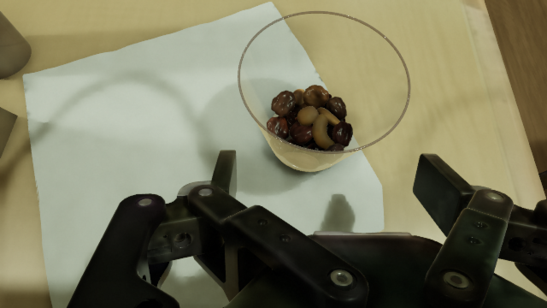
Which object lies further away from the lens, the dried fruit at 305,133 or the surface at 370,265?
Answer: The dried fruit at 305,133
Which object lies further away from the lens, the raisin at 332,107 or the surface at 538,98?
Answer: The surface at 538,98
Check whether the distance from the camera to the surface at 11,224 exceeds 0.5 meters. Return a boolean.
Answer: False
